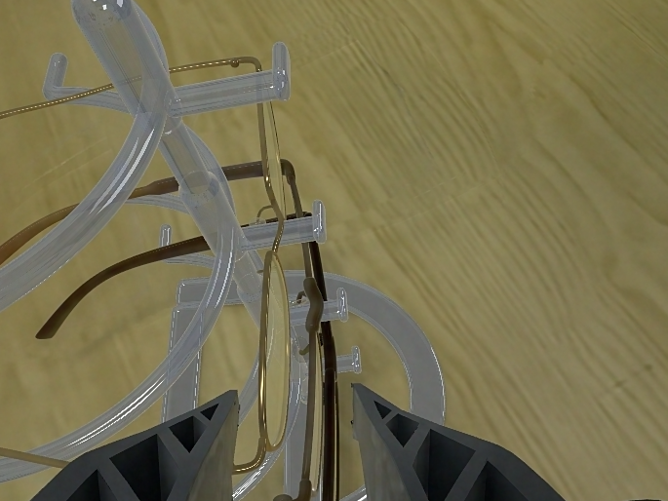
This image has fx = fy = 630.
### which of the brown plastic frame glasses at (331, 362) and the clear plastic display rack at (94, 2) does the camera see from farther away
the brown plastic frame glasses

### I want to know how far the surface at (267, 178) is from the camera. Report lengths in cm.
approx. 17.9 centimeters

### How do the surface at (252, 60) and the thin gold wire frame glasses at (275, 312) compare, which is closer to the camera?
the thin gold wire frame glasses at (275, 312)

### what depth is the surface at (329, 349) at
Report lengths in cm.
approx. 27.3 centimeters

